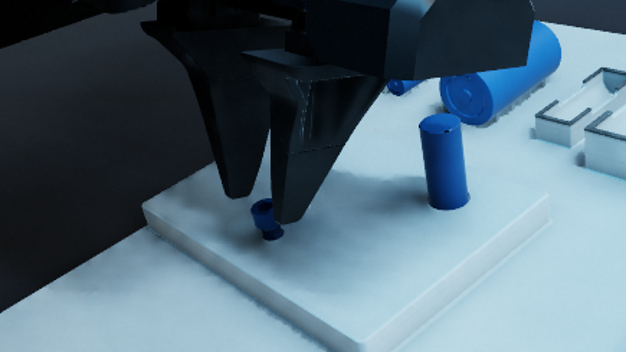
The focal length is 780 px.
Operator: Which of the surface at <590, 315> and the surface at <275, 25> is the camera farther from? Use a full sentence.
Robot: Ranking the surface at <590, 315> and the surface at <275, 25> by depth, the farther comes out as the surface at <275, 25>.
Operator: Compare the surface at <556, 23> with the short blue cylinder at <448, 176>: which one is closer to the camera? Use a full sentence.
Robot: Of the short blue cylinder at <448, 176> and the surface at <556, 23>, the one nearer the lens is the short blue cylinder at <448, 176>.
Operator: Say which is nearer to the lens: the surface at <87, 130> or the surface at <590, 285>. Use a full sentence.
Robot: Of the two, the surface at <87, 130> and the surface at <590, 285>, the one nearest the camera is the surface at <590, 285>.
